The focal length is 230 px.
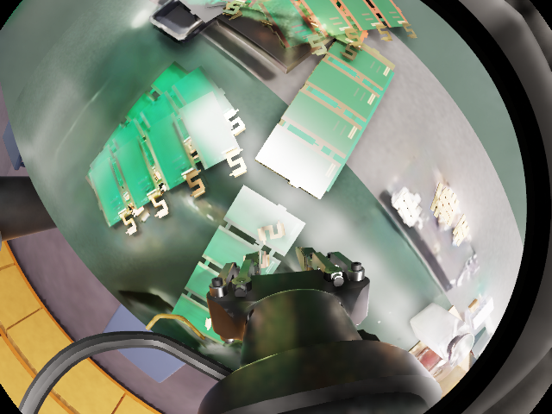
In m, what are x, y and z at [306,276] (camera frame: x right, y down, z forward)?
(0.019, 0.042, 0.132)

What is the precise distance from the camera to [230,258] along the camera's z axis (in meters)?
0.247

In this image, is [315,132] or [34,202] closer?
[315,132]

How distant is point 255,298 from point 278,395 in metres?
0.079

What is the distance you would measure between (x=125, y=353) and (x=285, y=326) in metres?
0.881

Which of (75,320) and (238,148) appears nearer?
(238,148)

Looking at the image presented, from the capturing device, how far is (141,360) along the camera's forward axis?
566 millimetres

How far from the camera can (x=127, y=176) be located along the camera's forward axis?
0.229 meters

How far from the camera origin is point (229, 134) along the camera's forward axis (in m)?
0.230

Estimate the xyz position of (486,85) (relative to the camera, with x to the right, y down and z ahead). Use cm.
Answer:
(38.6, -22.2, 24.0)

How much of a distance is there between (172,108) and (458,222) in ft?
1.357

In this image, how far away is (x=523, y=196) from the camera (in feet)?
0.860

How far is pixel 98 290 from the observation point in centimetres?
99.4

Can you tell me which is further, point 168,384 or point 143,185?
point 168,384

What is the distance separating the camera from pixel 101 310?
39.62 inches

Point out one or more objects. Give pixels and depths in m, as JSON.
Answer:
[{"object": "green boards", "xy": [287, 16], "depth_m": 0.200}, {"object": "white bottle", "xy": [438, 324], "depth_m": 0.221}, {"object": "green circuit board panel", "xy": [253, 215], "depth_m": 0.243}]

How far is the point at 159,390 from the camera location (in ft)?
3.526

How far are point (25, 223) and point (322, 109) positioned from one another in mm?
563
